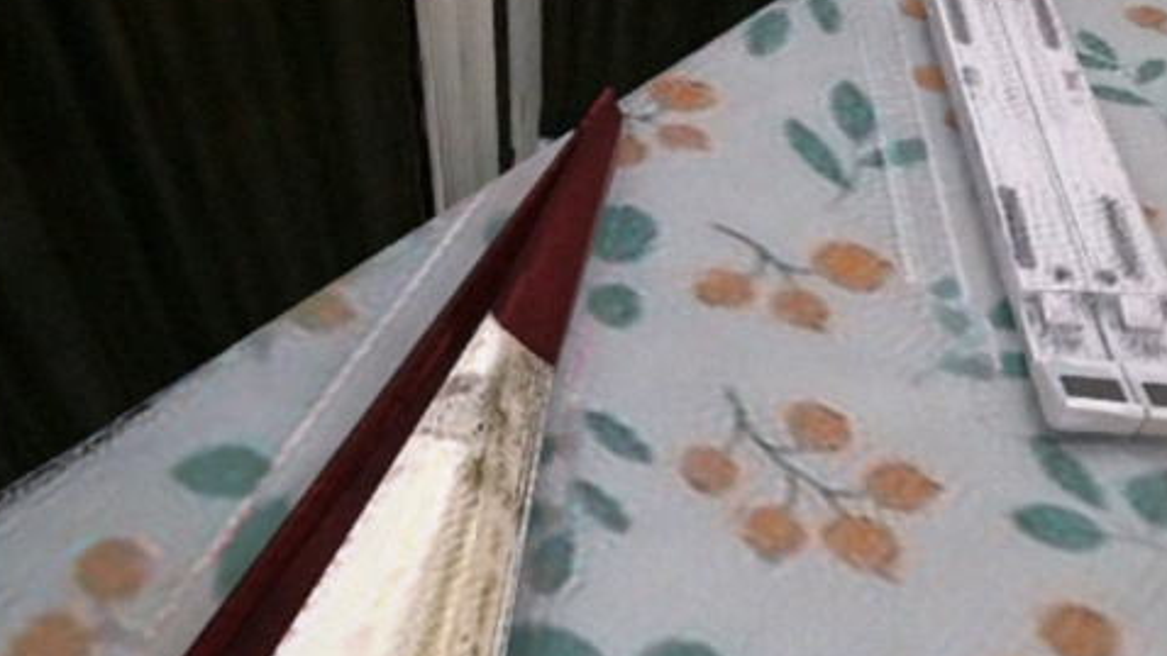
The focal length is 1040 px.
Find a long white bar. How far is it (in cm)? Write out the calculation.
Location: (1082, 196)
Endpoints: (991, 235), (1130, 183)
Size in pixels = √((1130 − 991)² + (235 − 183)²) = 148 px
Actual size ≈ 6.0 cm
Distance = focal length × actual size / size in pixels = 1040 × 6.0 / 148 = 42.2 cm
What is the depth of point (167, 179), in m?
0.655
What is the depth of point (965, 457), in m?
0.343
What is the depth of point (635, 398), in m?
0.366
